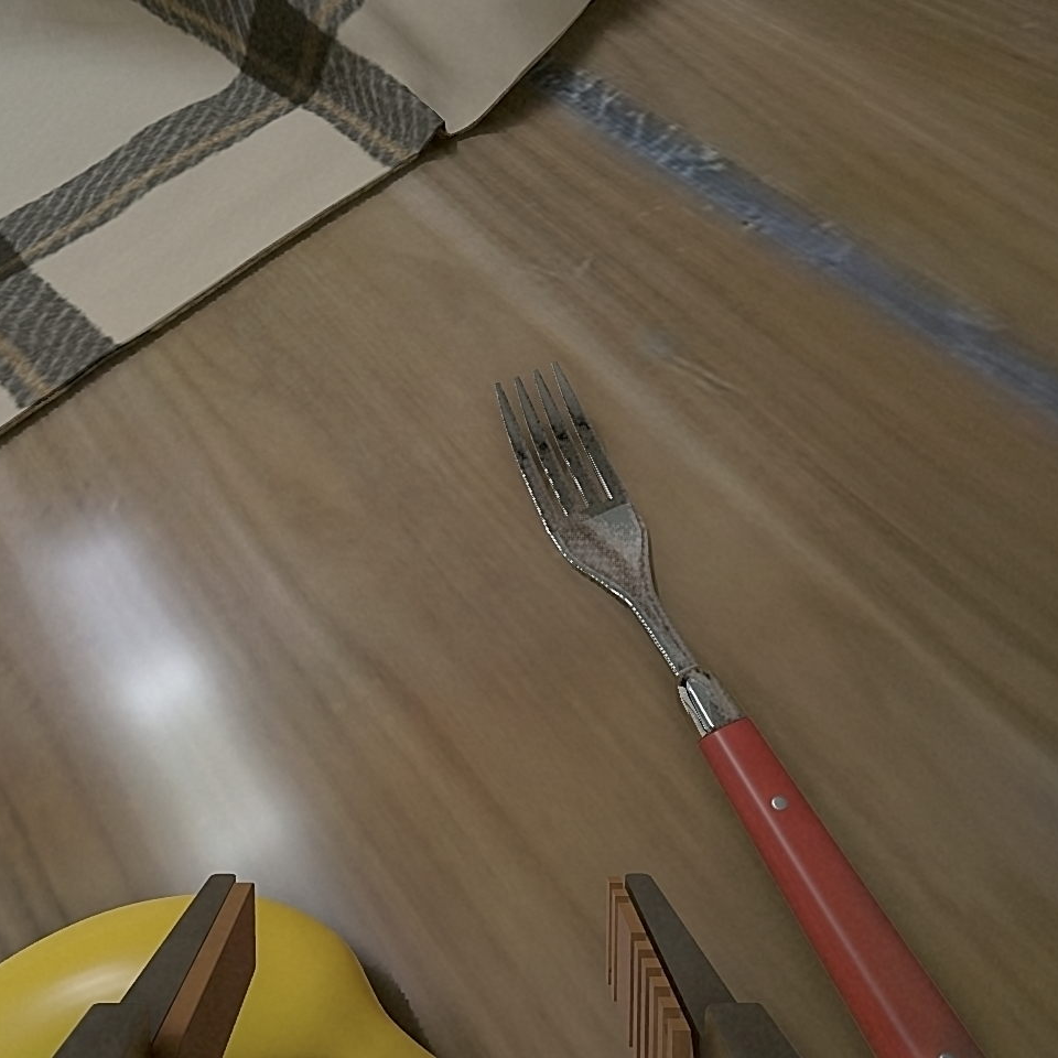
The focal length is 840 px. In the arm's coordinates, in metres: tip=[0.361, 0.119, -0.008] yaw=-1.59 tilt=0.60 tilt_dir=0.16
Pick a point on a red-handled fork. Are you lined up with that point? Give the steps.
Red-handled fork: at (898, 1012)
Spot straight below the gripper: (466, 951)
Error right in the image ≈ 0.081 m
Error up in the image ≈ -0.012 m
Image right, in the arm's axes = (cos(yaw), sin(yaw)) = (cos(-1.59), sin(-1.59)) = (-0.019, -1.000)
Image up, in the arm's axes = (-sin(yaw), cos(yaw)) = (1.000, -0.019)
Move = error right × image right + error up × image up = 0.081 × (-0.019, -1.000) + (-0.012) × (1.000, -0.019) = (-0.014, -0.081) m
New position = tip + move = (0.361, 0.119) + (-0.014, -0.081) = (0.347, 0.038) m
Length of the move = √((-0.014)² + (-0.081)²) = 0.082 m
Lined up (within 0.02 m)? 0.082 ≥ 0.02, so no
